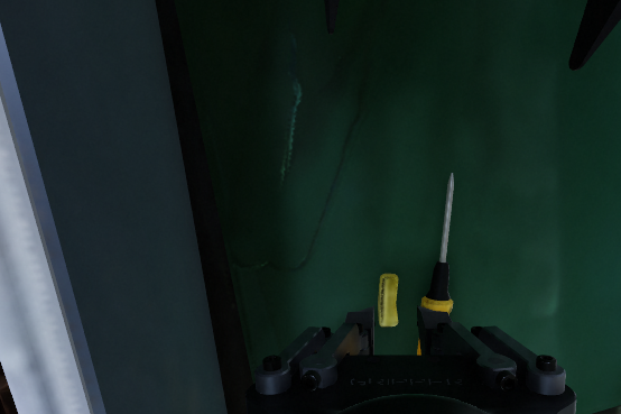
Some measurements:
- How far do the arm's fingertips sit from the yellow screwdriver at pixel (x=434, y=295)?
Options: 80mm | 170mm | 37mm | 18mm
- 37mm
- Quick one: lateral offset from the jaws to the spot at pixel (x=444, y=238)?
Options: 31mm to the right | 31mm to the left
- 31mm to the right
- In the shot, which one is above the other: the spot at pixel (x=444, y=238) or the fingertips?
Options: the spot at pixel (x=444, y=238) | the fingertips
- the spot at pixel (x=444, y=238)
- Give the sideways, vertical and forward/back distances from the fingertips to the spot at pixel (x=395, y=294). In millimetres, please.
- 1mm to the right; 1mm up; 28mm forward
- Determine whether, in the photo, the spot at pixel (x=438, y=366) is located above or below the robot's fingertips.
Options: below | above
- below
